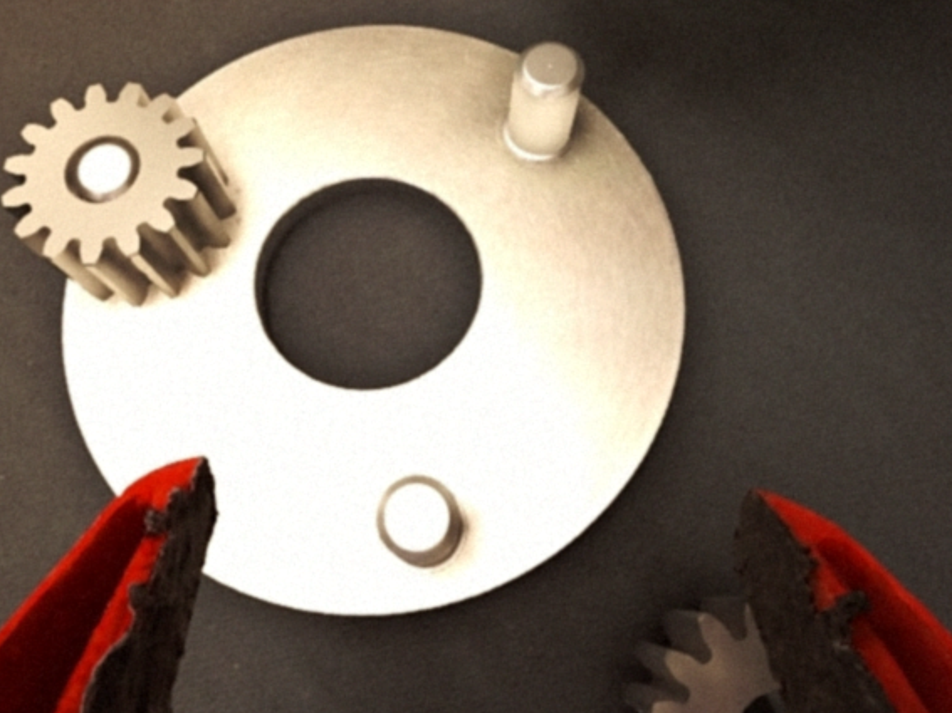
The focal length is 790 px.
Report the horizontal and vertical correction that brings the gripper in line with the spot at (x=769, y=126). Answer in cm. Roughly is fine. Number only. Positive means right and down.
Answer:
(+7, -3)
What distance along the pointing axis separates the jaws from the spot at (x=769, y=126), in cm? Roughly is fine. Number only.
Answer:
12
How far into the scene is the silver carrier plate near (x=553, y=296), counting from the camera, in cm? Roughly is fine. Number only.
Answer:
17
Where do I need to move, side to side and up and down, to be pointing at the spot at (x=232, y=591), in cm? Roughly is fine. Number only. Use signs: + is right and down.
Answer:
(-5, +5)
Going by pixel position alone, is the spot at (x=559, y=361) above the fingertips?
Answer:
yes
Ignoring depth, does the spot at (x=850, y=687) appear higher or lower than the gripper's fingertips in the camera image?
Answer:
lower
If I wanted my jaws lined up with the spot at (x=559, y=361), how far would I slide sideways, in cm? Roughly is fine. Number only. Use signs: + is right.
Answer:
+2
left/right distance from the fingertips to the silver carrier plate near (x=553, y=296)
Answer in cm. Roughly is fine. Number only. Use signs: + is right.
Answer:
+2
